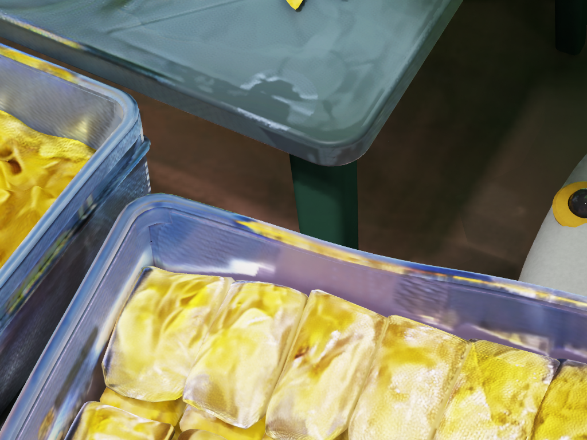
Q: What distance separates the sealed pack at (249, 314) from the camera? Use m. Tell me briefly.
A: 1.71 metres from the camera.
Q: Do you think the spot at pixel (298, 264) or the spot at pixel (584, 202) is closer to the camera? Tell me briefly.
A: It looks like the spot at pixel (298, 264) is nearer.
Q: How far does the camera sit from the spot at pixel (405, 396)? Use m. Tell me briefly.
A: The camera is 1.65 metres from the spot at pixel (405, 396).
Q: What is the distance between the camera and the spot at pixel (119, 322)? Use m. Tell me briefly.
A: It's about 1.72 metres away.
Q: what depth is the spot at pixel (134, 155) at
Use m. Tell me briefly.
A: 1.90 metres, roughly.
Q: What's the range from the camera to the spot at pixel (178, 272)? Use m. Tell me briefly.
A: It's roughly 1.80 metres from the lens.
